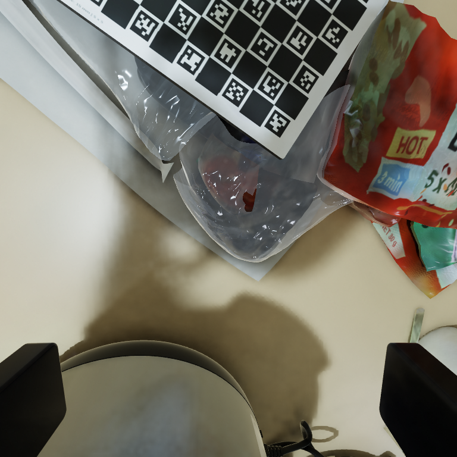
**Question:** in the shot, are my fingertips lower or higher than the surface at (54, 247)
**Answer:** Lower

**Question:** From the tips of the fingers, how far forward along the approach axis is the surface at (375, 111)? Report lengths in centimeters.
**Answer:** Roughly 15.0 cm

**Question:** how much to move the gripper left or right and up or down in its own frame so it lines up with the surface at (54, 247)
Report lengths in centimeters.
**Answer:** Left 17.4 cm; down 1.2 cm

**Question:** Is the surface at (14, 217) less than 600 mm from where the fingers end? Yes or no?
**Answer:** Yes

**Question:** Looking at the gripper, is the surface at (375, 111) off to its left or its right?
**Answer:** Right

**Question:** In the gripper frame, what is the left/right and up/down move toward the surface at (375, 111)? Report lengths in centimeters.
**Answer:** Right 12.4 cm; up 11.1 cm

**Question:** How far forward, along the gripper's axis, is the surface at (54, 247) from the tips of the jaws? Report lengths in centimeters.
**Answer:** Roughly 17.1 cm

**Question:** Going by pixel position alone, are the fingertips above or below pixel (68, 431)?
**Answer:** Above

